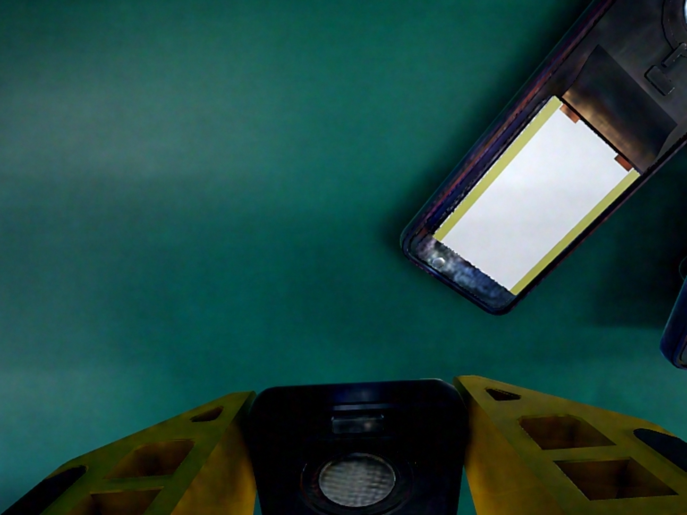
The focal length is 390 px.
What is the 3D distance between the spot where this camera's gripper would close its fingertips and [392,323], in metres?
0.054

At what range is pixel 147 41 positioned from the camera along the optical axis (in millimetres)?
105

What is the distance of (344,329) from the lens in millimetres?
145

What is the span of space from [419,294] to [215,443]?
0.290ft

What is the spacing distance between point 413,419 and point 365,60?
92 mm

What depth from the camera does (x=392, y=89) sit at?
0.364 ft

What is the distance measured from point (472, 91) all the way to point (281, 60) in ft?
0.178

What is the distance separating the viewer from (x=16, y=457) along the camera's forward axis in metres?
0.171

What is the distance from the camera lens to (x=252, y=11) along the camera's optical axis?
102 mm

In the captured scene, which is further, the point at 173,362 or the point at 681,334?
the point at 173,362

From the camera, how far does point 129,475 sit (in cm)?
6.7

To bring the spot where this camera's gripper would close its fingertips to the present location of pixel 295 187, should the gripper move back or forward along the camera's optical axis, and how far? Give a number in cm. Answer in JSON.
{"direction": "forward", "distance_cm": 2.8}

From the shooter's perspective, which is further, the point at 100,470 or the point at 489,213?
the point at 489,213

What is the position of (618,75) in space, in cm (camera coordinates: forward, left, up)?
(10.1, -7.1, 4.7)

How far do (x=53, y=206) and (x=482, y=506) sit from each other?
0.144 metres

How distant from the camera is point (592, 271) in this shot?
13.6cm

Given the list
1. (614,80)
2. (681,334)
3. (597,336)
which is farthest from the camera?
(597,336)

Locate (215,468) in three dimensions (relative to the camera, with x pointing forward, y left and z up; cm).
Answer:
(6.7, 2.2, -3.6)

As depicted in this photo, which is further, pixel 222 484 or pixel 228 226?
pixel 228 226

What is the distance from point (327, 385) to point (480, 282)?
0.217ft

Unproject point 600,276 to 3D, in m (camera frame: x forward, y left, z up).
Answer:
(0.137, -0.090, -0.007)

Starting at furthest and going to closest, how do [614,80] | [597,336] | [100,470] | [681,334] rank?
[597,336]
[681,334]
[614,80]
[100,470]

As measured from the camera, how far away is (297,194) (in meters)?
0.123

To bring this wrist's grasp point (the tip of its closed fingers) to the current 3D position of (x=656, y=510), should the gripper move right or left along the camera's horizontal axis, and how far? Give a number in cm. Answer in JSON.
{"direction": "right", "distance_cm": 3.4}

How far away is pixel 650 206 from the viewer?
0.415 ft

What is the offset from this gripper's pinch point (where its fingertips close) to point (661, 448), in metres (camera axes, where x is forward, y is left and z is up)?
(-0.036, -0.044, 0.006)
